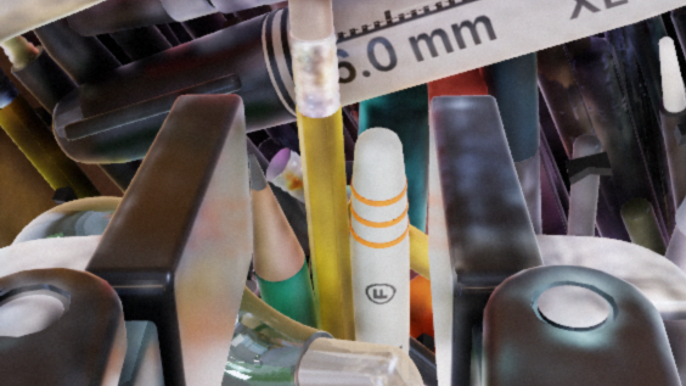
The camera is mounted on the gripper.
Question: Is the spot at pixel [571, 83] inside 200 mm of the manipulator's finger tips?
(A) Yes (B) No
Answer: A

Question: Forward distance along the approach axis, fingertips to the long yellow pencil at [324, 110]?
(A) 94 mm (B) 60 mm (C) 39 mm
Answer: C

Question: Camera view: the spot at pixel [56, 110] left or right of the gripper?
(A) left (B) right
Answer: A

Question: Sideways move to line up with the marker at [382, 318], please.
Answer: right by 4 mm

